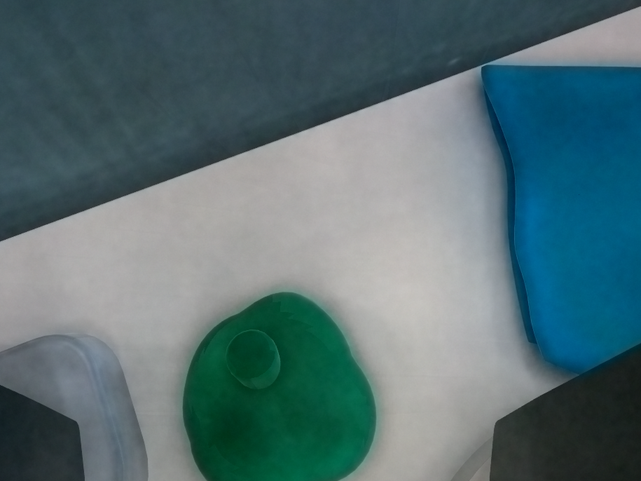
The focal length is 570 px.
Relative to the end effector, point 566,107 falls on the right.
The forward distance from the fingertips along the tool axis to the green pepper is 39 mm.
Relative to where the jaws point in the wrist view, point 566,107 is 49 mm up.
